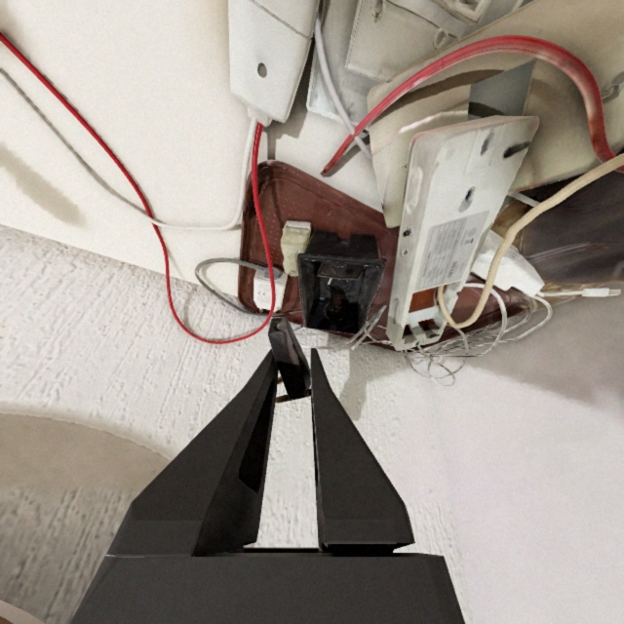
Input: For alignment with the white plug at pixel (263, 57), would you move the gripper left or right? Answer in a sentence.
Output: From the hand's current position, the white plug at pixel (263, 57) is to the left.
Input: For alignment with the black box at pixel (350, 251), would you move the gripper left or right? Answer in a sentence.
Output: From the hand's current position, the black box at pixel (350, 251) is to the right.
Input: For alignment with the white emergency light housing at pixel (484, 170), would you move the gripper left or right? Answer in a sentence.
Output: From the hand's current position, the white emergency light housing at pixel (484, 170) is to the right.
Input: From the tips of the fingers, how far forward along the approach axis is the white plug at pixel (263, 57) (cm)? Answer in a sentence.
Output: Measured along the approach axis, the fingertips are short of the white plug at pixel (263, 57) by 7.2 centimetres.
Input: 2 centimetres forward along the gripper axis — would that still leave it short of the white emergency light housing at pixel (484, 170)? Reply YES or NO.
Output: YES
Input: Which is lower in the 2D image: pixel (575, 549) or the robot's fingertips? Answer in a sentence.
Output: In the 2D image, pixel (575, 549) appears lower than the robot's fingertips.
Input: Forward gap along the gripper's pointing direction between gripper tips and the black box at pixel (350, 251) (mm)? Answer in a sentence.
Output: The approach-axis offset between the TCP and the black box at pixel (350, 251) is 75 millimetres.
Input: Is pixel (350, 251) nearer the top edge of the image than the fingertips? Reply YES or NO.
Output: YES.
